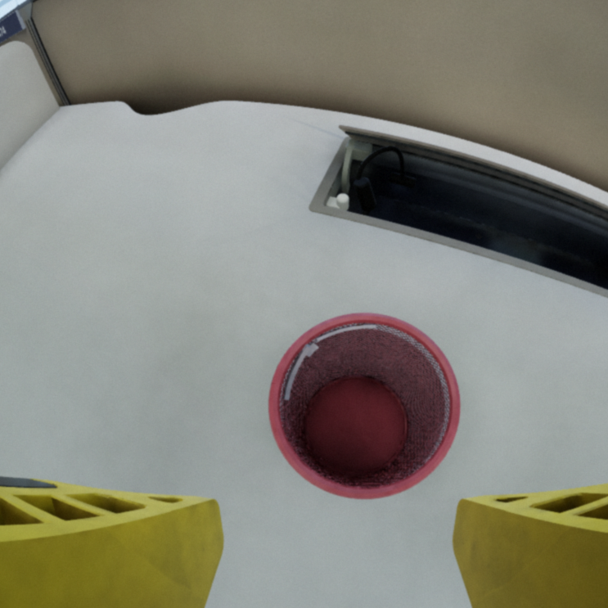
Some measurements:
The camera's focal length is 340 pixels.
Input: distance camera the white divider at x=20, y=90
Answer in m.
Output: 0.448 m.
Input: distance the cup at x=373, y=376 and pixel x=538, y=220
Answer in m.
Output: That's roughly 0.354 m.
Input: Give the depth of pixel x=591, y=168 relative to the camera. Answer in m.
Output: It's about 0.335 m away.
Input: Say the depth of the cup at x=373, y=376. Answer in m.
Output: That's 0.248 m.
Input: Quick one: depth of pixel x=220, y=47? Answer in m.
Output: 0.399 m from the camera.
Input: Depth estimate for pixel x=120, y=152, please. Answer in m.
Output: The depth is 0.429 m.
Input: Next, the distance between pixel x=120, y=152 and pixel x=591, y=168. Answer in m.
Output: Roughly 0.684 m in a straight line.
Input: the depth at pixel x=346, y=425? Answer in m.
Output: Somewhere near 0.239 m.
